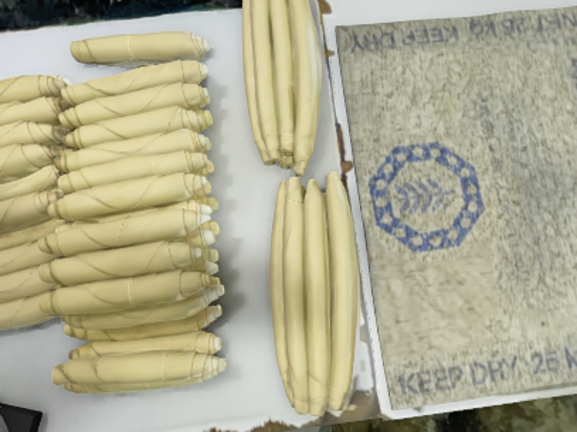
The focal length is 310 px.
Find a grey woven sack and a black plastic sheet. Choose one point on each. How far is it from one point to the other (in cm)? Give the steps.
Grey woven sack: pixel (457, 196), depth: about 44.3 cm
Black plastic sheet: pixel (12, 16), depth: about 46.9 cm
Offset across the image: about 71.6 cm
Depth offset = 46.9 - 44.3 = 2.6 cm
Straight-line distance = sqrt(offset across the image^2 + depth offset^2) = sqrt(71.6^2 + 2.6^2) = 71.6 cm
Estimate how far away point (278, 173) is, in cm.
44.9
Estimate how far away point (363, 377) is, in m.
0.415
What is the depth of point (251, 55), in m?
0.446
